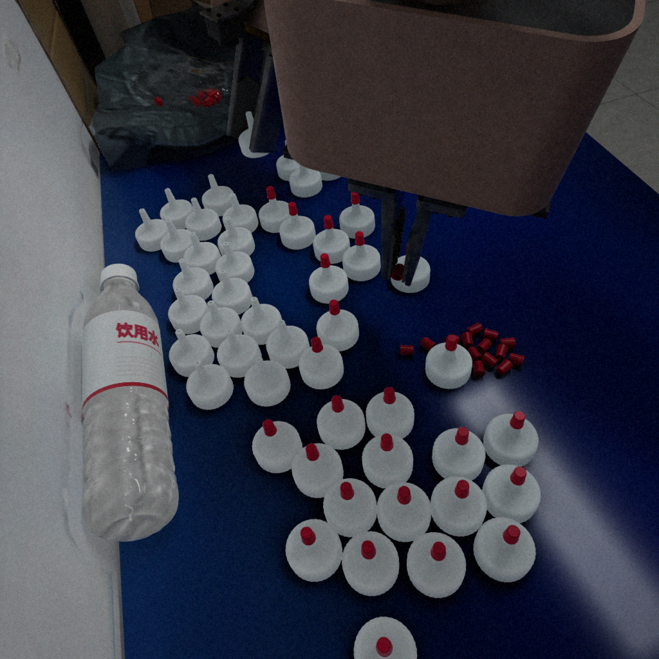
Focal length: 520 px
From the clear water bottle at x=132, y=481 to the finished cap at x=335, y=284 it is 21.7 cm.
In camera coordinates, the clear water bottle at x=132, y=481 has a depth of 30.1 cm.
The red-tipped white cap at x=329, y=365 lies at roughly 38.2 cm from the camera.
The camera's distance to the finished cap at x=335, y=284 comes out to 43.2 cm.
The spot at pixel x=459, y=470 appears at a camera distance of 32.4 cm.
Weighing the spot at pixel x=113, y=217 against the spot at pixel x=359, y=605 for camera distance, the nearer is the spot at pixel x=359, y=605.
From the camera's viewpoint, the closer of the spot at pixel x=422, y=152 and the spot at pixel x=289, y=457 is the spot at pixel x=422, y=152.
